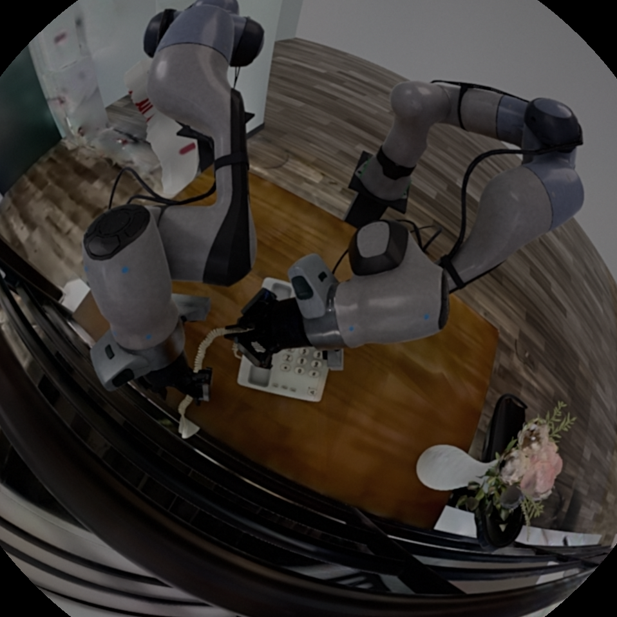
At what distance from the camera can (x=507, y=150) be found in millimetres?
273

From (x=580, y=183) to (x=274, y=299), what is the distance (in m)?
0.530

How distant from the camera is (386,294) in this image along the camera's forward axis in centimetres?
28.3

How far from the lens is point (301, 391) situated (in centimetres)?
49.2

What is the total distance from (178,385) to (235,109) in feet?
1.255

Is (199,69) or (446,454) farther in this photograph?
(446,454)

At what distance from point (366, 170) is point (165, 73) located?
0.644 meters

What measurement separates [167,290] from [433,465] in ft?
1.822

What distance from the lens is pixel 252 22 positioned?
0.831 ft

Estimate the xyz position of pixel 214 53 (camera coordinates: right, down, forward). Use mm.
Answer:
(-115, -315, 206)

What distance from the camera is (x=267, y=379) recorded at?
19.46 inches

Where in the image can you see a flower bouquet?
(540, 468)

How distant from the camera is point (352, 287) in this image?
0.318 m

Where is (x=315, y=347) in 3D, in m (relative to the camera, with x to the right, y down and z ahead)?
(0.010, 0.051, 0.345)

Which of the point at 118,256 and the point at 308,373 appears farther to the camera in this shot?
the point at 308,373

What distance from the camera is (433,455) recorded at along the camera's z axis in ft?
1.501

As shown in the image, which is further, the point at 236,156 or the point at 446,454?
the point at 446,454

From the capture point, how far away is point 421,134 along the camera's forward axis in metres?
0.513
